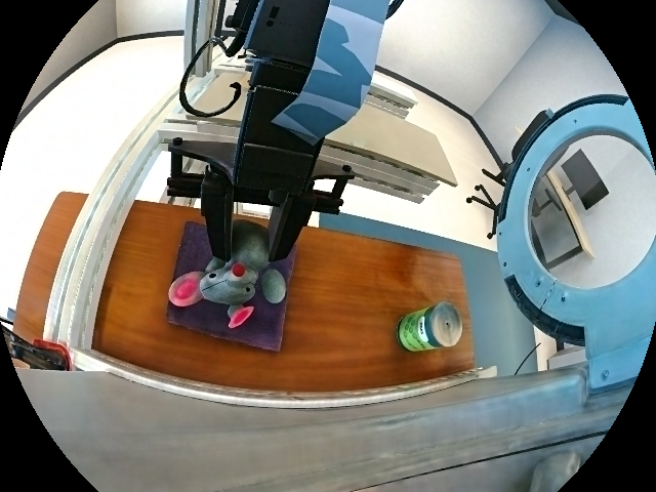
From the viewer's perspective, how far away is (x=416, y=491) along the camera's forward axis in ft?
0.237

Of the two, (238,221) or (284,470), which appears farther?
(238,221)

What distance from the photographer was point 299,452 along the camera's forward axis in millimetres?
84

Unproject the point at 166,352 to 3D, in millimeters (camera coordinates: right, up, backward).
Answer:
(-139, -91, -151)

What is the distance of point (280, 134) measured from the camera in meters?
0.064

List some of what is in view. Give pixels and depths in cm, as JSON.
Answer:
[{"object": "green can", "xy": [445, 323], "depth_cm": 18.6}, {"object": "grey plush mouse", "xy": [253, 235], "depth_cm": 13.6}]

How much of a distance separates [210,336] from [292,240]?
0.398ft

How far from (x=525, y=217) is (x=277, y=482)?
0.923ft

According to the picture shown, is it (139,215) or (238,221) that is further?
(139,215)

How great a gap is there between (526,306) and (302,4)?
0.813 ft

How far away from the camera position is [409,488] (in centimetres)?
7.4

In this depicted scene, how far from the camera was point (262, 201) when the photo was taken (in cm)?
11.9

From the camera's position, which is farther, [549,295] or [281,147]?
[549,295]

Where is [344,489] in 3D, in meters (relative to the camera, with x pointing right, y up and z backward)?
(0.009, -0.123, -0.070)

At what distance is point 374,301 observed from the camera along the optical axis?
0.238 metres

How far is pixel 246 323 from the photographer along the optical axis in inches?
7.11

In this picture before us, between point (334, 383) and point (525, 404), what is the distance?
16.1 cm

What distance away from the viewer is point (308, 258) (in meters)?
0.235
